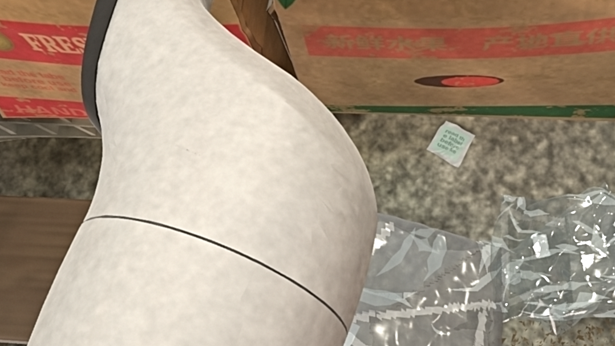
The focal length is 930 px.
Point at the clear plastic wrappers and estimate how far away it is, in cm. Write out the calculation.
Pixel: (544, 260)
Endpoints: (597, 187), (612, 317)
Span in the image = sqrt((612 - 597)^2 + (317 - 187)^2) = 131 px
Actual span ≈ 14.0 cm
Distance from the camera = focal length * actual span / span in the image = 930 * 14.0 / 131 = 99.4 cm
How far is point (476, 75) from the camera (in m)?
0.755
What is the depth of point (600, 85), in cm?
76.2
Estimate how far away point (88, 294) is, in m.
0.311
